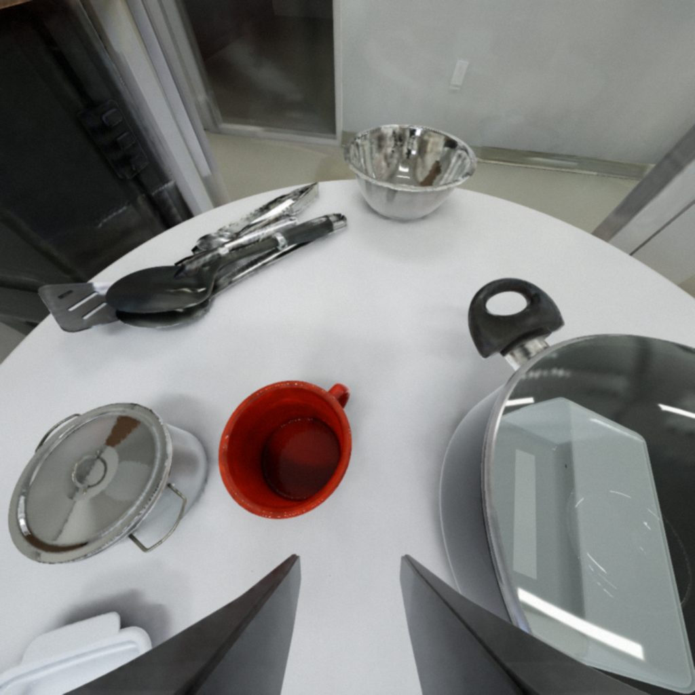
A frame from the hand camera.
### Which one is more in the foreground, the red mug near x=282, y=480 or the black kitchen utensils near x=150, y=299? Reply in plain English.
The nearer one is the red mug.

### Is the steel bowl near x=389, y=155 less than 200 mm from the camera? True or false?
False

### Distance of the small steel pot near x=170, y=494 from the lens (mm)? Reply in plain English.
192 mm from the camera.

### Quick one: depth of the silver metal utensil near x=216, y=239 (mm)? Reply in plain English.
Somewhere near 383 mm.

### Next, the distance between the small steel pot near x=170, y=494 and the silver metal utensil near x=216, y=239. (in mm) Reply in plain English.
Approximately 335 mm.

